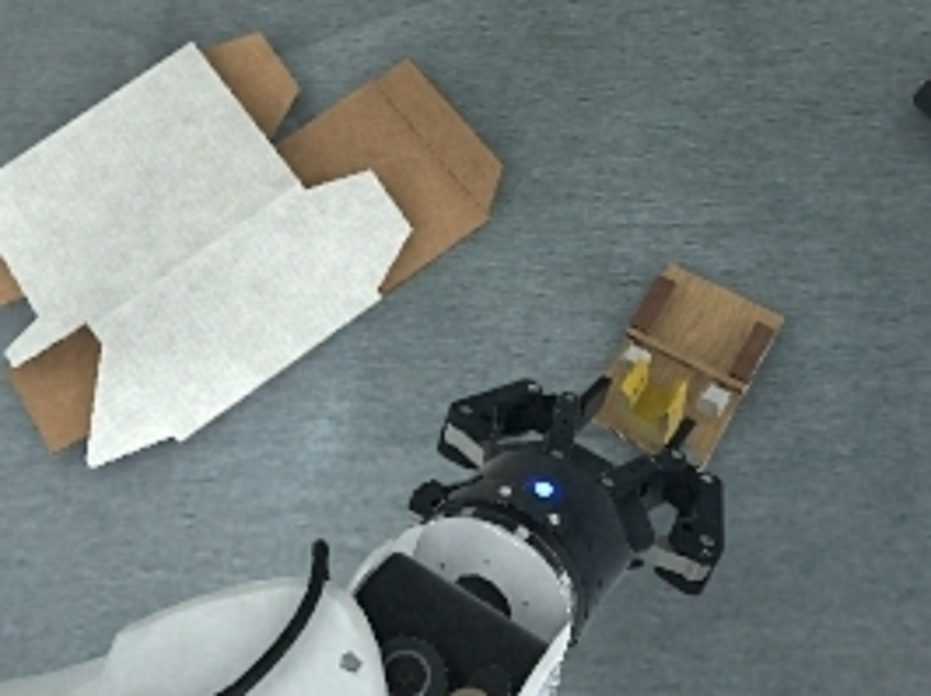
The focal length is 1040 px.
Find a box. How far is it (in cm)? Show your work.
Pixel: (285, 243)
Opposite edges: (7, 360), (426, 80)
Size in the image = √((426 − 7)² + (360 − 80)²) = 504 px
True size ≈ 30.2 cm
Depth = focal length × true size ÷ size in the image = 1040 × 30.2 ÷ 504 = 62.3 cm
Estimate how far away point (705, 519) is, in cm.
45.5
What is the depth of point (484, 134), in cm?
65.5
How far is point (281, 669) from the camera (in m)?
0.31
